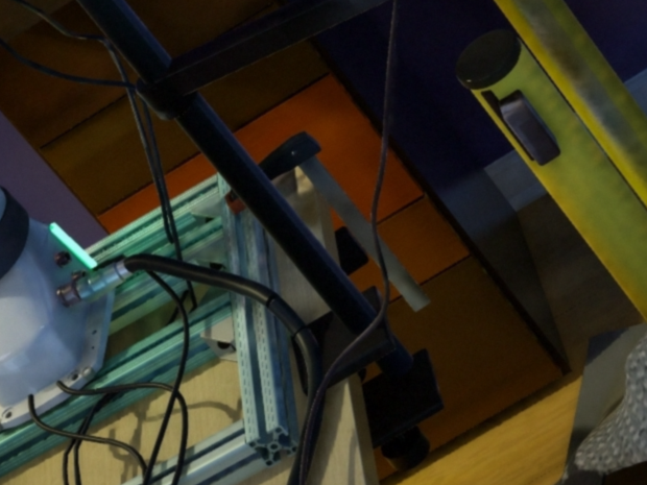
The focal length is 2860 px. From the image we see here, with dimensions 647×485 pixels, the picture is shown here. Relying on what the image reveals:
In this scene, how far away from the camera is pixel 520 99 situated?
2535 mm

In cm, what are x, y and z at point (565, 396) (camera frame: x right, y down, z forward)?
(32.3, 20.6, 381.8)

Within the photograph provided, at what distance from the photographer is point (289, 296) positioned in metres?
2.798

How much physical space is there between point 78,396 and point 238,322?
18.8 centimetres

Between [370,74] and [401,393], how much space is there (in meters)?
1.027

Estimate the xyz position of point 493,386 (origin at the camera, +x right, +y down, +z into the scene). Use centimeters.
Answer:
(22.6, 19.2, 381.2)

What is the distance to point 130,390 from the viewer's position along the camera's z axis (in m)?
2.813

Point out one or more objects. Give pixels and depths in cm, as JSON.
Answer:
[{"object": "yellow beam", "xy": [578, 172], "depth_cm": 260.9}]

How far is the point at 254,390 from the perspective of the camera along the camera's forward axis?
2.659 m

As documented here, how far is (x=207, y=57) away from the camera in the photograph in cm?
245.8

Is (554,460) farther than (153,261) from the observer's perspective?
Yes

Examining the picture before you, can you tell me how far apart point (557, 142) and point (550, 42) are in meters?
0.613

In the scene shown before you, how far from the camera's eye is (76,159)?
3.518 metres

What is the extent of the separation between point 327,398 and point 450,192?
3.692 ft

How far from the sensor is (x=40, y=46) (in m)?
3.414

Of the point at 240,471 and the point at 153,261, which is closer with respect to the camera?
the point at 240,471

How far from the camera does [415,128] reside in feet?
12.380

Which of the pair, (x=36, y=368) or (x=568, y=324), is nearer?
(x=36, y=368)
